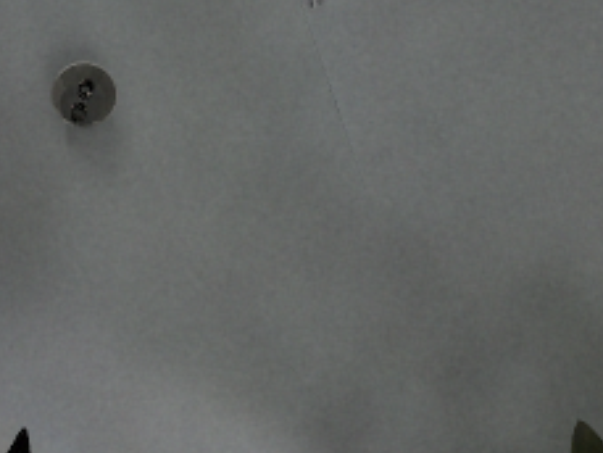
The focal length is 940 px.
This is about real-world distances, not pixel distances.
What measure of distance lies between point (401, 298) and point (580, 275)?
0.221 metres

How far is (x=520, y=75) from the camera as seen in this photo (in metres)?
1.139

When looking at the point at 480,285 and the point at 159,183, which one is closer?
the point at 159,183

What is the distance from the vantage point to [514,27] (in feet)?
3.732

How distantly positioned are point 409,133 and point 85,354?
443 millimetres

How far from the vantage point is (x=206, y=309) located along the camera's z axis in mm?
1043

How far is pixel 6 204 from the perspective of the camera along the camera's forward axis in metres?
0.984

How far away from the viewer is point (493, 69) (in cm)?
113.1

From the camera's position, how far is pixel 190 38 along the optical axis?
103.5 centimetres

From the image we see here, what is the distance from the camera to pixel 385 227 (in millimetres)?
1097

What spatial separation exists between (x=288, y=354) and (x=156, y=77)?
1.117 ft

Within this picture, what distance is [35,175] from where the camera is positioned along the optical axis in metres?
0.991

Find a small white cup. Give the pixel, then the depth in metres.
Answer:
(69,85), 0.995 metres

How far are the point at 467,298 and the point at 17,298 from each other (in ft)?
1.671

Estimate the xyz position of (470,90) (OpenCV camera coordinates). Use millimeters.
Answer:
(196, -161, 1123)

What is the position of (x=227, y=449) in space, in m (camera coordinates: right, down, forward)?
(-0.082, 0.240, 1.051)
